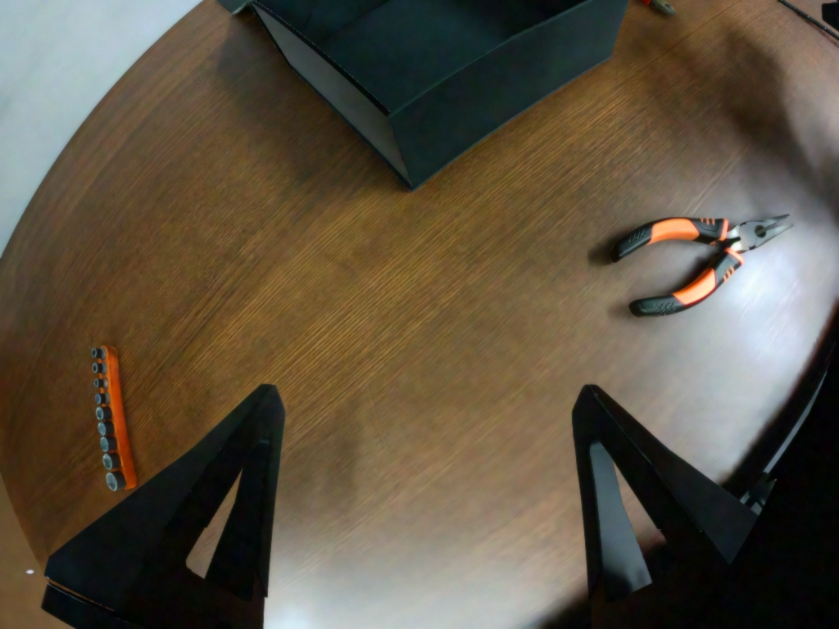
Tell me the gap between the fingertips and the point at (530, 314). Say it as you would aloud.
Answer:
one hundred thirty millimetres
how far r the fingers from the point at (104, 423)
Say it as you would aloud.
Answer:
two hundred ninety-four millimetres
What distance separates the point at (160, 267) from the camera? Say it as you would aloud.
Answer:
two hundred seventy-one millimetres
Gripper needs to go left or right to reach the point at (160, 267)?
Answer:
left
